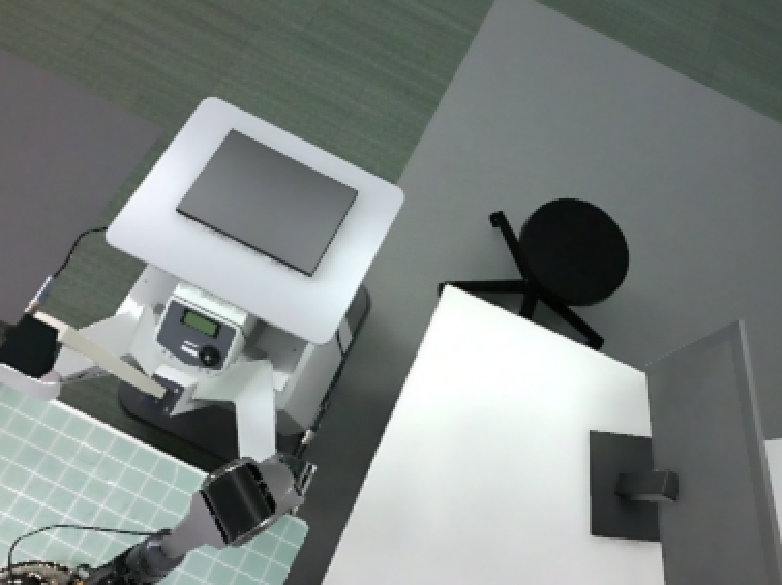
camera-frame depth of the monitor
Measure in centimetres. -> 104.3 cm
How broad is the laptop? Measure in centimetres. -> 31.9 cm
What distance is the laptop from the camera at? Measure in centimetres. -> 132.0 cm
